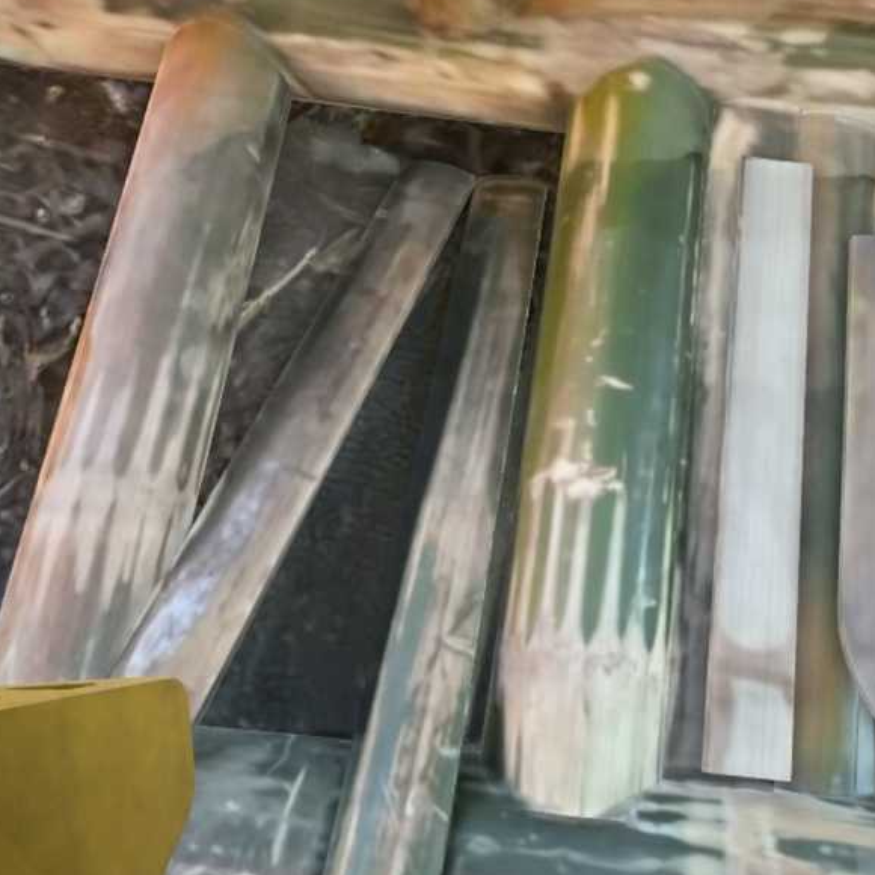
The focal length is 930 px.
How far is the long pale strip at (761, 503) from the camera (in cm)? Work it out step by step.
Real size ~ 31.7 cm
Edges: (745, 776), (783, 161)
Size in pixels = sqrt((783 - 745)**2 + (776 - 161)**2) = 616 px
Distance = focal length * real size / size in pixels = 930 * 31.7 / 616 = 47.9 cm
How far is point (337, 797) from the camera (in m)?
0.40
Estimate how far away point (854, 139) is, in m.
0.52
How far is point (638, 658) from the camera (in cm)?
42.3
